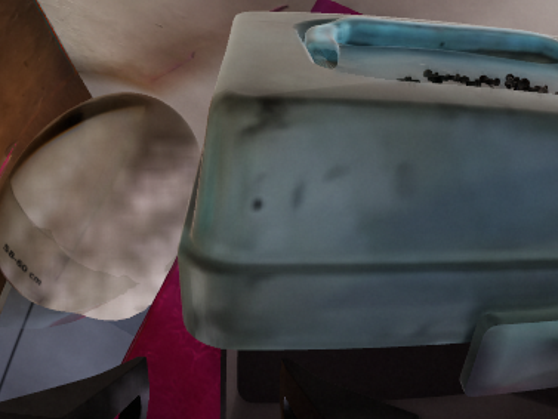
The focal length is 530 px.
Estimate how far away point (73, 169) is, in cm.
44.6
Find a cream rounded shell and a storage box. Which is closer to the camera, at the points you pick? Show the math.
Cream rounded shell: pixel (129, 185), depth ~ 45.7 cm
Storage box: pixel (481, 252), depth ~ 7.1 cm
Comparison: 7.1 < 45.7
Answer: storage box
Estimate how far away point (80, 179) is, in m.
0.44
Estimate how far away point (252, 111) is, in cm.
6.4
